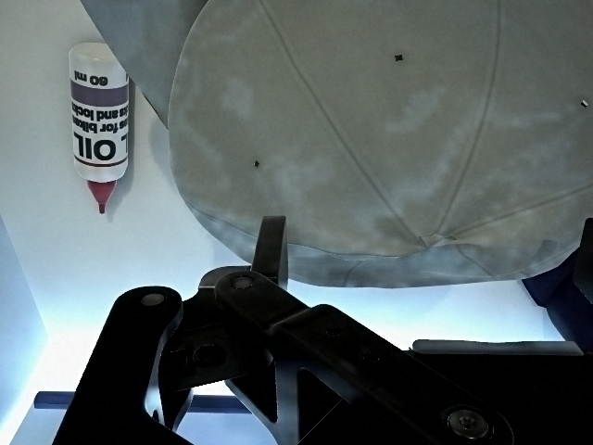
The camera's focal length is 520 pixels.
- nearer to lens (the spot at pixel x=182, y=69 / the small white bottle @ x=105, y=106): the spot at pixel x=182, y=69
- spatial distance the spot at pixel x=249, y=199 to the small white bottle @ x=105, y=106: 25cm
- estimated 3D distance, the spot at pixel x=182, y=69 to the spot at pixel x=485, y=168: 12cm
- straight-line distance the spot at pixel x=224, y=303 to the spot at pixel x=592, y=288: 10cm
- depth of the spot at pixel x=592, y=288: 15cm
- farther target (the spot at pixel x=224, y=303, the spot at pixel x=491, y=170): the spot at pixel x=491, y=170
